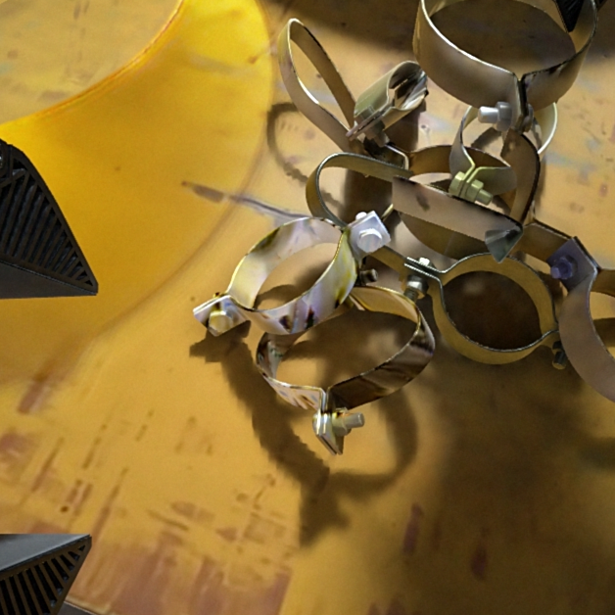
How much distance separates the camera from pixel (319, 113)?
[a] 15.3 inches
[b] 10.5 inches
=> a
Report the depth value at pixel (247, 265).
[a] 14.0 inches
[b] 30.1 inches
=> a
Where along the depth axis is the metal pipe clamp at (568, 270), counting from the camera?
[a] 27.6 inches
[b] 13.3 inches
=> b
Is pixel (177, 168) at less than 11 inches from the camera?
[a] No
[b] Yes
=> a
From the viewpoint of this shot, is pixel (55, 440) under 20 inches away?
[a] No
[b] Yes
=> b
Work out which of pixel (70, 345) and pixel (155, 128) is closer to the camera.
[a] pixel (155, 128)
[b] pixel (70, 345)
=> b
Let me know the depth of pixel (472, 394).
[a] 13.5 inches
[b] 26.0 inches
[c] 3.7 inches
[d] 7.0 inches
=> a
